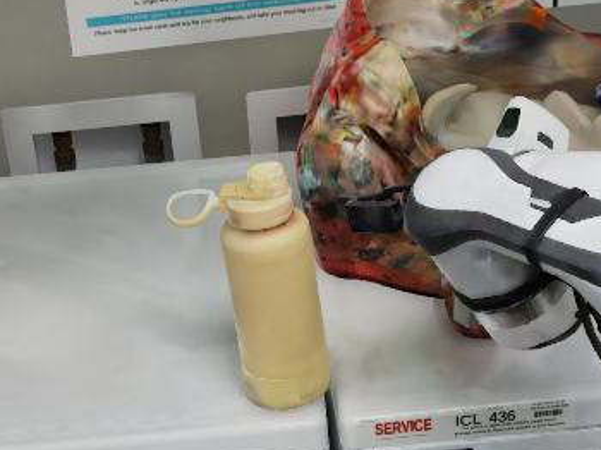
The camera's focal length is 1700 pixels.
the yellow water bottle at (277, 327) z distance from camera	172 centimeters
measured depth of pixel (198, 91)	240 centimeters
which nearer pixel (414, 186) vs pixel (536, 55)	pixel (414, 186)
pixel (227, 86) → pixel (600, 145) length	69 centimeters
